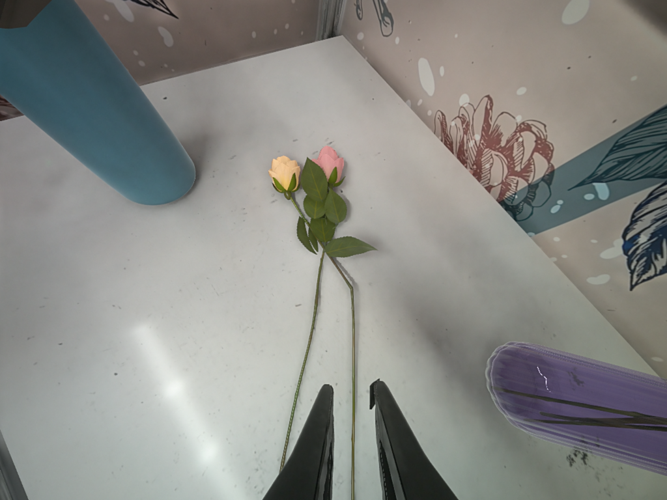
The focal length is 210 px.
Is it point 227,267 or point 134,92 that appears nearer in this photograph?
point 134,92

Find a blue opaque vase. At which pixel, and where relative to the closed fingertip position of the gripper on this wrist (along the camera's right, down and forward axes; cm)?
(73,99), offset (-20.3, -17.3, 7.1)

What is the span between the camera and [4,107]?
0.320 m

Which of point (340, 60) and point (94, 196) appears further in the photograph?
point (340, 60)

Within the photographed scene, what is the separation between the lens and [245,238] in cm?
29.4

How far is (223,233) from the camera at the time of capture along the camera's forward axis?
0.955ft

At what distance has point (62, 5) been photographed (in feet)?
0.446

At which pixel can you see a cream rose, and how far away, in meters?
(283, 165), 0.299 meters

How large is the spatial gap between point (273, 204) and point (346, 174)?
5.27 inches

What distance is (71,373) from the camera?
21.8 centimetres

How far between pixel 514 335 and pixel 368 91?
51.2 cm

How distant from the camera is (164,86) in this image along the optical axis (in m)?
0.347

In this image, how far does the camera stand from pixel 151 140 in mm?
217

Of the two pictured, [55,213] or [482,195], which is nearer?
[55,213]

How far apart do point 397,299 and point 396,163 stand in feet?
0.801

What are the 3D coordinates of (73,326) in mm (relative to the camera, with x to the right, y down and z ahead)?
(-282, 83, 230)

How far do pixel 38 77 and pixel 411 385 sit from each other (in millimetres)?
438

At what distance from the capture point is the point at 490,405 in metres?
0.286

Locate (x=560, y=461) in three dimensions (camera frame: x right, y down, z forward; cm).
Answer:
(30.1, 28.0, 28.1)
